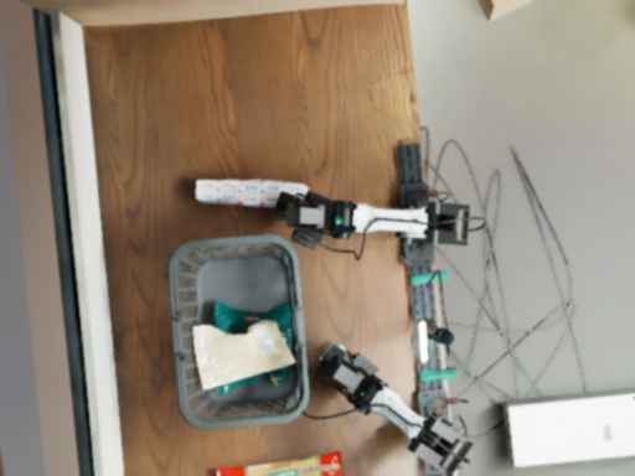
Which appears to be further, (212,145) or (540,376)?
(540,376)

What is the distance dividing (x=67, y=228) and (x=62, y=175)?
127 mm

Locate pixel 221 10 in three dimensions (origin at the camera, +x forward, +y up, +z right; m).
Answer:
(4.403, 0.538, -0.227)

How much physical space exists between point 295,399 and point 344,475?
0.29 m

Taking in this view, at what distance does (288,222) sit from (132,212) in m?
0.52

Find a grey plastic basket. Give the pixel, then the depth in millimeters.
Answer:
[263,290], 4525 millimeters

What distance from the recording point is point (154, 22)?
457.9 centimetres

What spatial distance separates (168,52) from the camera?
4.58m

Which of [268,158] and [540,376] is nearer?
[268,158]

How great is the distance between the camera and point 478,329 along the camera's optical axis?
17.224 feet

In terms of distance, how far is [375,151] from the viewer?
4550 millimetres

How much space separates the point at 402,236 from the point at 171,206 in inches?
23.69

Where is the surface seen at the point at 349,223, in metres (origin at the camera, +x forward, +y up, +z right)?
(4.168, 0.032, 0.071)

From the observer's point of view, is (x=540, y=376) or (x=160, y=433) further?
(x=540, y=376)

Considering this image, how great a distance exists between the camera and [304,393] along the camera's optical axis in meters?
4.26

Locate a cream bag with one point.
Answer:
(264,356)

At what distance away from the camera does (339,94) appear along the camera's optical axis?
14.954 feet

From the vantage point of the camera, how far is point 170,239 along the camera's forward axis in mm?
4567

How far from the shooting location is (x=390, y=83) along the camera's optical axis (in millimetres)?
4553
